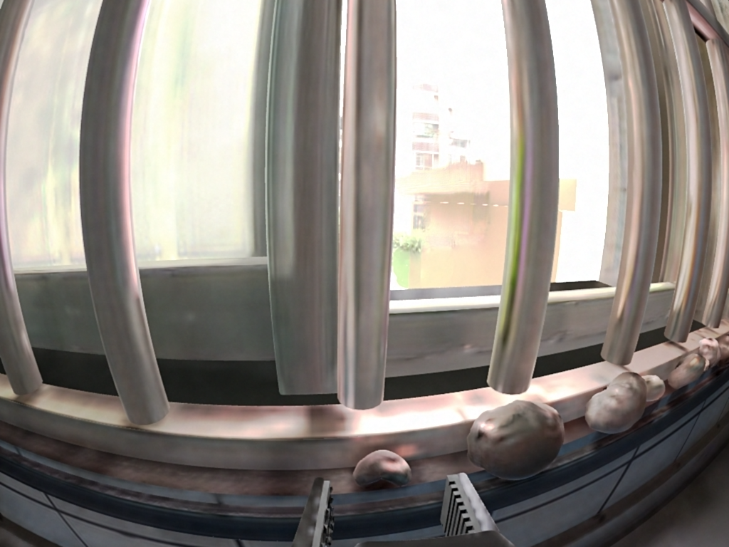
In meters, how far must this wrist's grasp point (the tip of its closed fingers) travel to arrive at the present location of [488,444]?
0.056

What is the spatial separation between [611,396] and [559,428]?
57 mm

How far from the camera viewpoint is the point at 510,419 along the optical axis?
0.426ft

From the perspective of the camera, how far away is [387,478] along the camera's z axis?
0.427 feet

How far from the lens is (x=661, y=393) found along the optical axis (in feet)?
0.487

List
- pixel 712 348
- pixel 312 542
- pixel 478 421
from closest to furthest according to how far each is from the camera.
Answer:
pixel 312 542, pixel 478 421, pixel 712 348

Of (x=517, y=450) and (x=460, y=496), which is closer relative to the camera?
(x=460, y=496)

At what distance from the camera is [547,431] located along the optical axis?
0.401 feet

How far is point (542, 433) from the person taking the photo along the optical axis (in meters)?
0.121

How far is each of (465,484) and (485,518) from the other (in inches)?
0.74

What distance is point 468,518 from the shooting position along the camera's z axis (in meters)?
0.076

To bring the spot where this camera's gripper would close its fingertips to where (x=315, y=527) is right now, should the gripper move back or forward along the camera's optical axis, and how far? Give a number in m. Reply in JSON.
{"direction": "back", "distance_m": 0.026}

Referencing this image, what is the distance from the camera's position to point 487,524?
0.072 m

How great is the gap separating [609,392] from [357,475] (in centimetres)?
15.5

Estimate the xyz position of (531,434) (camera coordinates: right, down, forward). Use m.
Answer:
(0.075, 0.072, 0.121)

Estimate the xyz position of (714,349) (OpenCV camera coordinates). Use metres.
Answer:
(0.328, 0.071, 0.173)

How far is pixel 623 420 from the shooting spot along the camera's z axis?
0.134 m

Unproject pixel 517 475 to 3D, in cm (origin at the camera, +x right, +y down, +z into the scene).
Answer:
(7.2, 9.4, 12.1)

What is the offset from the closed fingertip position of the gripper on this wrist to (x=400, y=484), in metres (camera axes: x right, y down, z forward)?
(0.007, 0.014, 0.030)

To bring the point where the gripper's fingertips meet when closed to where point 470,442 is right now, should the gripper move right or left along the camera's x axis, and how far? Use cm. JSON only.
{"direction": "right", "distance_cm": 4.2}

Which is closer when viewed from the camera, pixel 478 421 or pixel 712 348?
pixel 478 421

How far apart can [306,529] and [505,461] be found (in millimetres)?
95

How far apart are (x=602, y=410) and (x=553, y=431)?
5.7 centimetres

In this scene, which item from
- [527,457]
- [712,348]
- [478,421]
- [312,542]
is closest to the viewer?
[312,542]

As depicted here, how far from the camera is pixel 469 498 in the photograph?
3.38 inches

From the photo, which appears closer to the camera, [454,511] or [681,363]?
[454,511]
